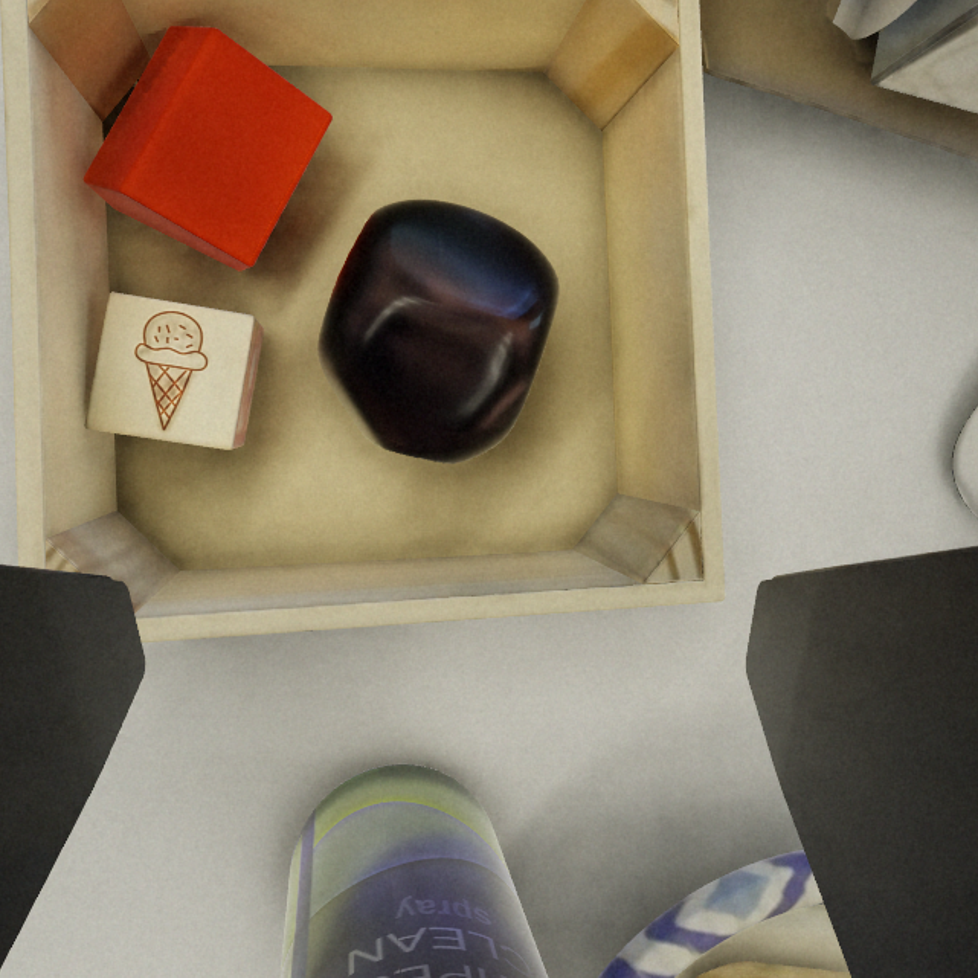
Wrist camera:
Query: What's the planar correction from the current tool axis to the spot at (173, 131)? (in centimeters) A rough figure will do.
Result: The alignment correction needed for the spot at (173, 131) in the end effector's frame is 6 centimeters left and 2 centimeters up.
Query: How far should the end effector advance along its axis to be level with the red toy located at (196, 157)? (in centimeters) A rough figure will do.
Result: About 13 centimeters.
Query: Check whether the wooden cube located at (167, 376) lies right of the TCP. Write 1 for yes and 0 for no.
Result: 0
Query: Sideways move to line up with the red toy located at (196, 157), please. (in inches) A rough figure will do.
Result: Probably 2 inches left.
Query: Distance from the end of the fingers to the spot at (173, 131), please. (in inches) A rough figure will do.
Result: Looks like 5 inches.
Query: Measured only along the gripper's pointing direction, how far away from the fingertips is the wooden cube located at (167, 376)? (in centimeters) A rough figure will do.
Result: About 11 centimeters, forward only.
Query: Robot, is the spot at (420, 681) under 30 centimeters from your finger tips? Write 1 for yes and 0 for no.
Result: 1
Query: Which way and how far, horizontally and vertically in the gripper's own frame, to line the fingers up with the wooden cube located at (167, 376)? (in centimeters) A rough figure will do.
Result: Move the gripper 6 centimeters left and 3 centimeters down.
